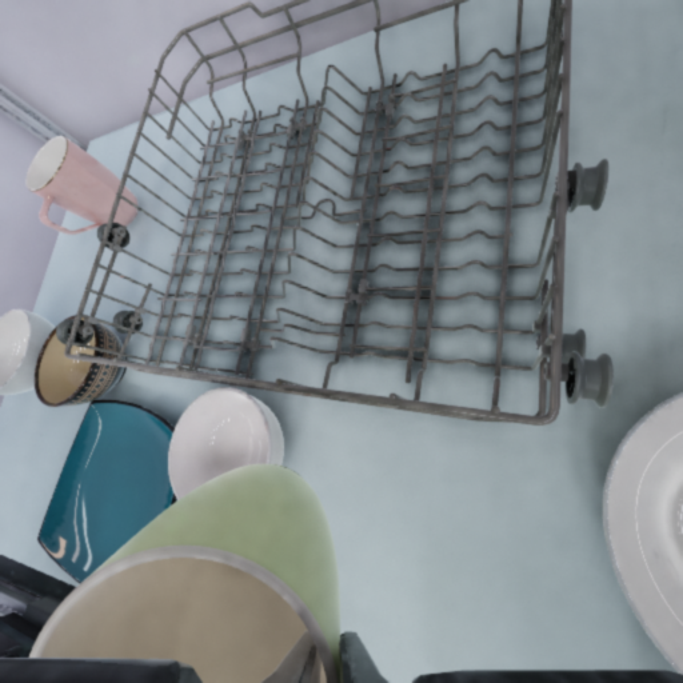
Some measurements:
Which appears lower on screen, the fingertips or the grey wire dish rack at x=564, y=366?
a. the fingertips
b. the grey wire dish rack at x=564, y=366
a. the fingertips
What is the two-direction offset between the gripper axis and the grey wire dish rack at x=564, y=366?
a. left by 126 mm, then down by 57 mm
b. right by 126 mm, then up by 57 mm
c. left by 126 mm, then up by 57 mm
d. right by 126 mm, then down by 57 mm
b. right by 126 mm, then up by 57 mm
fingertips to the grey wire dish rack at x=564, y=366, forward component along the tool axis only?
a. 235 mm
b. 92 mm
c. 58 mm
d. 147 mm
b. 92 mm
